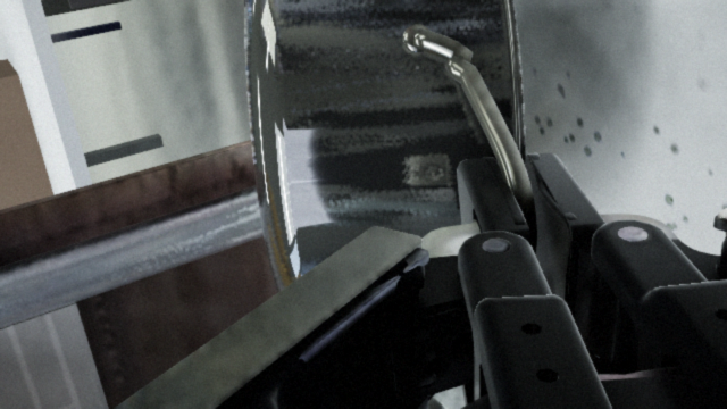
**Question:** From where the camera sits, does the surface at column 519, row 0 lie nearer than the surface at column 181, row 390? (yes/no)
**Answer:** No.

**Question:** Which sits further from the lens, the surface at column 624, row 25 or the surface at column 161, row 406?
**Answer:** The surface at column 624, row 25.

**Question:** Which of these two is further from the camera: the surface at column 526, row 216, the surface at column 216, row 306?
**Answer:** The surface at column 216, row 306.

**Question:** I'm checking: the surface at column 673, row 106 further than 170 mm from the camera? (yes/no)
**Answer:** Yes.

